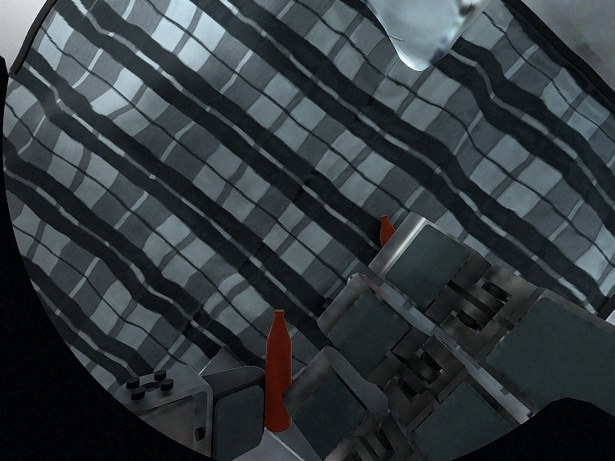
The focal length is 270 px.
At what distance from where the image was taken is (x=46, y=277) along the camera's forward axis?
0.20 m

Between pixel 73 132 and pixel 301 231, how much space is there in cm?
16.2

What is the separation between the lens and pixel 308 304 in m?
0.17

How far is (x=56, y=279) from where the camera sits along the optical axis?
0.19 m

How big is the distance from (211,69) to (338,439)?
8.34 inches

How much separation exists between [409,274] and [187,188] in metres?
0.15

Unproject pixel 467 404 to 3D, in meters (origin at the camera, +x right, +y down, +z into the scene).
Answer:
(0.042, 0.046, 0.072)

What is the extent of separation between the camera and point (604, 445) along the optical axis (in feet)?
0.04

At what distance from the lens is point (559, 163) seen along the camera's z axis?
168 mm

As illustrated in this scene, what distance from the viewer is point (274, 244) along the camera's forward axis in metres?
0.19

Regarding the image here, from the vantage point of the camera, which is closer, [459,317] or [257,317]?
[459,317]

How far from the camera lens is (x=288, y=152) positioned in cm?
18.1

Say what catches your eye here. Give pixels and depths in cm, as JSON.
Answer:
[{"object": "red tapered cylinder", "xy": [278, 371], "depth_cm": 10.8}]

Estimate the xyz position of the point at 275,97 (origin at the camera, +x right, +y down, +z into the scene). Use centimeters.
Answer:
(-2.1, -8.8, 18.1)

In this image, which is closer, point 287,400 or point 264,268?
point 287,400

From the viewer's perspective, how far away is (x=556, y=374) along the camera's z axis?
0.201 feet

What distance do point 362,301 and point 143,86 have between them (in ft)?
0.64

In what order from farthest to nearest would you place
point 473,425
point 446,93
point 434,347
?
point 446,93 > point 434,347 > point 473,425
